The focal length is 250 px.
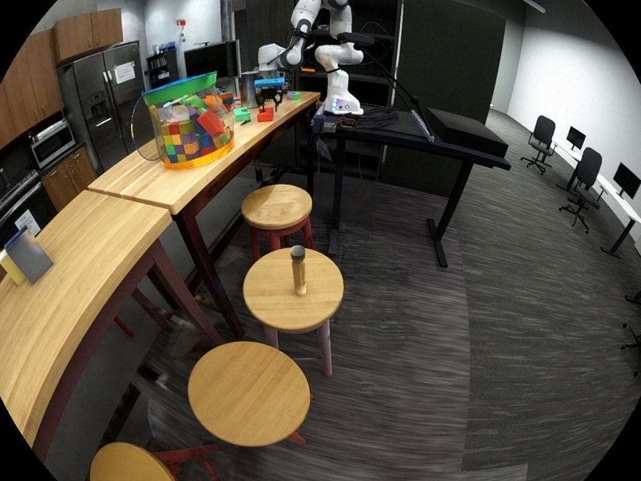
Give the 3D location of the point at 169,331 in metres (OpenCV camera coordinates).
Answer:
(-0.943, 0.566, 1.267)

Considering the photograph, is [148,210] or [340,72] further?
[340,72]

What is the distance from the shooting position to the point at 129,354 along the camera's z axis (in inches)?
43.39

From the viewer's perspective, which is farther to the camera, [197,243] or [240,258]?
[240,258]

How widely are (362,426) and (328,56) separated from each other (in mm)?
1858

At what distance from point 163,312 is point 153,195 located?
729mm

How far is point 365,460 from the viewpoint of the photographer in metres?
0.813

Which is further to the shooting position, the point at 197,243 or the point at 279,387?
the point at 197,243

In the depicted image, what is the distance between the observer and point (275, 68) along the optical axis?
0.922m

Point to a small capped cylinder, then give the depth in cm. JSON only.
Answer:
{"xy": [299, 250], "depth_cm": 63.8}

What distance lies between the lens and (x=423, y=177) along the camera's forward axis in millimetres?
2344

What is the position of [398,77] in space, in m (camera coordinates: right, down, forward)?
(0.687, -1.432, 1.763)

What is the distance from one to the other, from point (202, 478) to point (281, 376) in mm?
918

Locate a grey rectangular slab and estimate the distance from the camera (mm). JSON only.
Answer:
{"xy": [45, 263], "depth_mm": 370}

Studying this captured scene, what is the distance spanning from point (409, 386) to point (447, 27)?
8.583ft

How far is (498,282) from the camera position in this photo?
1.577m

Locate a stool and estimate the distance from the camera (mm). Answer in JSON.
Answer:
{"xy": [226, 398], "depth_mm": 511}

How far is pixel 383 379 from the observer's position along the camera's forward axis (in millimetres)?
1128

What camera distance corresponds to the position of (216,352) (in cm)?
60.2

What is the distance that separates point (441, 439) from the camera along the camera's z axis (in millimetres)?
847
